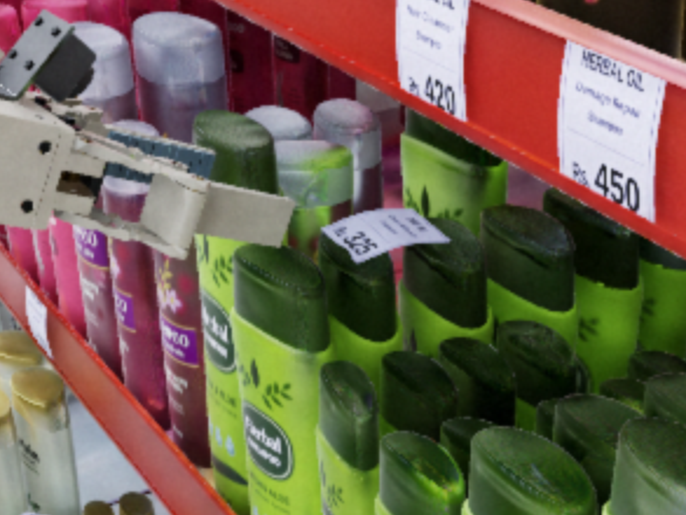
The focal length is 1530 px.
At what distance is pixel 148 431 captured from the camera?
860 mm

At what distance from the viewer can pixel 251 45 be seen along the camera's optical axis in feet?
3.780

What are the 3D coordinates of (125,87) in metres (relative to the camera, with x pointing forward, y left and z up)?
(0.853, 0.121, 0.094)

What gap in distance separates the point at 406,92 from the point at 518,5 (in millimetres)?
76

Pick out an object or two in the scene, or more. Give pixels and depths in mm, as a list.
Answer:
- white price label (368, 237): 698 mm

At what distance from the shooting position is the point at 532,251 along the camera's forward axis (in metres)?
0.694

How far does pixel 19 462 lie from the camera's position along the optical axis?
3.686 feet

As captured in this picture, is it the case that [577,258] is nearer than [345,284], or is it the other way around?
[345,284]

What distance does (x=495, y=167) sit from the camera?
0.754 meters

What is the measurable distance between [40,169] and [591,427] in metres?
0.220

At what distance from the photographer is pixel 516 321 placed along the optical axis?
0.695 meters

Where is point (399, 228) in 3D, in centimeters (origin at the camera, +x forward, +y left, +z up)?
(70.5, -2.6, 1.3)

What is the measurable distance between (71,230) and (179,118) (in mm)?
122

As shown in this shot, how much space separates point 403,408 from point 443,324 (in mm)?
55

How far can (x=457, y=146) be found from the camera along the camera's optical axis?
2.472 ft

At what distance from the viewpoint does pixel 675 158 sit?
40.3 centimetres
